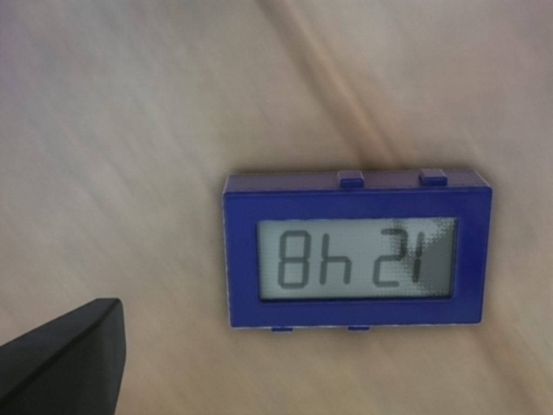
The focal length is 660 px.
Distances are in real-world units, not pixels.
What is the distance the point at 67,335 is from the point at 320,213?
7.0 centimetres

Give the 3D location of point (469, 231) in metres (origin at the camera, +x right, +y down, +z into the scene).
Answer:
(0.042, 0.005, 0.144)

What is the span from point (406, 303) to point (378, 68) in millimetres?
54

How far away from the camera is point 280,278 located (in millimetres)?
150

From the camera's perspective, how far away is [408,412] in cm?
17.8

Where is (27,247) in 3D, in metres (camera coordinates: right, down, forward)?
(-0.062, 0.010, 0.163)

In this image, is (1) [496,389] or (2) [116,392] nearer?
(2) [116,392]

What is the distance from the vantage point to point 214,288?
167 millimetres

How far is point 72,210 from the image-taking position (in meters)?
0.160

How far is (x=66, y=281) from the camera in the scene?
0.166m

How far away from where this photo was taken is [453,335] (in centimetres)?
17.0

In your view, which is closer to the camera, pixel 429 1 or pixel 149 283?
pixel 429 1

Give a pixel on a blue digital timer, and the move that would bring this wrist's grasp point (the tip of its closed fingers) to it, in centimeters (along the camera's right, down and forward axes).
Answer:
[385, 231], offset (0.9, -1.5, 3.9)

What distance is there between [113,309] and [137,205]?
63mm

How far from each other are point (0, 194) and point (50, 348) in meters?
0.089

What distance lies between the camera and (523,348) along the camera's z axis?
0.171 metres

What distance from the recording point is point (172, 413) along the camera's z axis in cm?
17.9

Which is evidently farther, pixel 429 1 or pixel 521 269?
pixel 521 269
